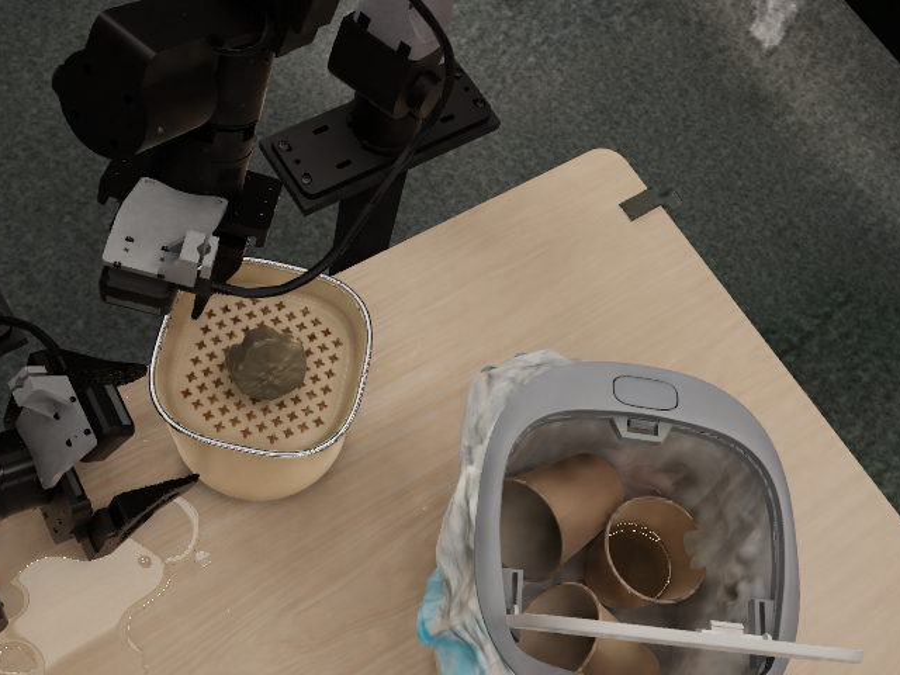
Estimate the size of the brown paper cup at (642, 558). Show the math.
Physical size ≈ 7.1 cm
Edges: (635, 498), (648, 604)
Size in pixels = √((648 − 635)² + (604 − 498)²) = 107 px
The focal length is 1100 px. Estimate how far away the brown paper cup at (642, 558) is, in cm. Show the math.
Depth = focal length × physical size ÷ size in pixels = 1100 × 7.1 ÷ 107 = 73.0 cm
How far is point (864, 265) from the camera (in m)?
1.864
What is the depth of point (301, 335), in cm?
79.6
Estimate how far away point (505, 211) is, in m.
1.000
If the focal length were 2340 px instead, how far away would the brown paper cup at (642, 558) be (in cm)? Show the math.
Depth = focal length × physical size ÷ size in pixels = 2340 × 7.1 ÷ 107 = 155.3 cm
